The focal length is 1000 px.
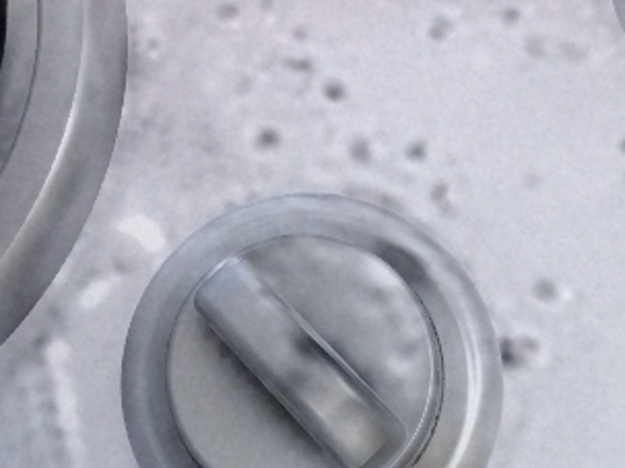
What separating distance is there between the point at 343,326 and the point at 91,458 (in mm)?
43

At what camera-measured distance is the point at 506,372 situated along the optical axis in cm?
14.4

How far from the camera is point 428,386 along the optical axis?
132 millimetres

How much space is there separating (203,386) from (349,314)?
0.022 m

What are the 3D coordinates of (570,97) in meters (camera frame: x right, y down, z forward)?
(0.038, -0.020, 0.153)

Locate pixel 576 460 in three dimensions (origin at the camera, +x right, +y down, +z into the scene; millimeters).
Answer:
(35, 31, 140)

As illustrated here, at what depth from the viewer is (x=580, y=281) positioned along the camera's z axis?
14.6cm

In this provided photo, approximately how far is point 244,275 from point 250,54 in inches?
1.76

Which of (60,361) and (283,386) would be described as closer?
(283,386)

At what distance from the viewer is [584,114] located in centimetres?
15.2

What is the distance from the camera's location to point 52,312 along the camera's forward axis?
15.2 centimetres

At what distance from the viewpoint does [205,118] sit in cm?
15.7

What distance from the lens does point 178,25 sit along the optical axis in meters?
0.162

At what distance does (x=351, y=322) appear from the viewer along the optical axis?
13.5 cm
